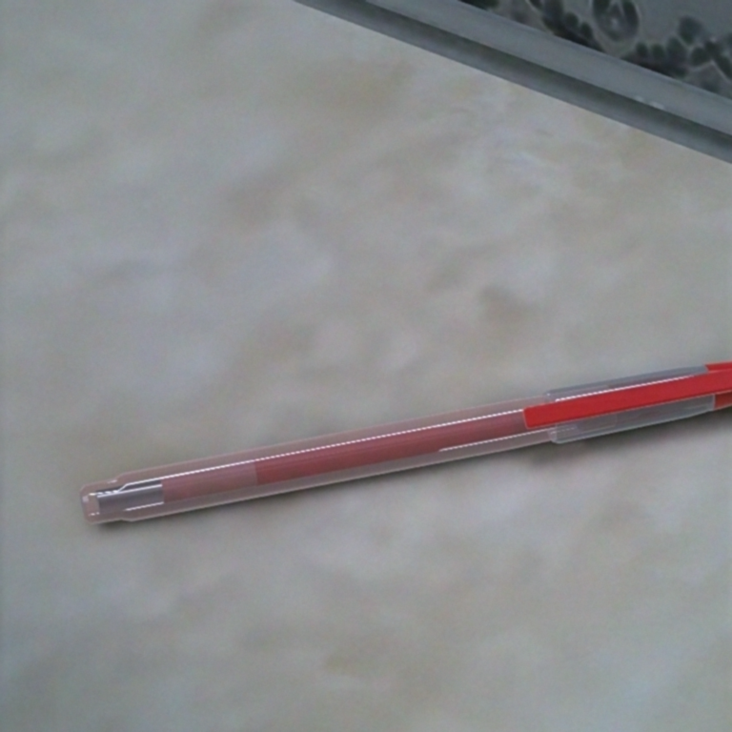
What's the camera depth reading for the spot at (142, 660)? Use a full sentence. Measured from the camera, the spot at (142, 660) is 565 mm away.
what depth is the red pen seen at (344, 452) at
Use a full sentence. The distance between the lens and the red pen seen at (344, 452) is 595 mm.
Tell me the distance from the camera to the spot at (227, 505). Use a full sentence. The spot at (227, 505) is at a depth of 597 mm.
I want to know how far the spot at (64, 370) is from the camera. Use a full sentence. From where the picture was taken, the spot at (64, 370) is about 629 mm away.
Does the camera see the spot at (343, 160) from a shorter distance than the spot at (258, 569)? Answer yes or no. no
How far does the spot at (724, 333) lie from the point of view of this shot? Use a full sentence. In camera coordinates, the spot at (724, 333) has a depth of 636 mm.
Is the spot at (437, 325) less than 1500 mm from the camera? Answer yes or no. yes
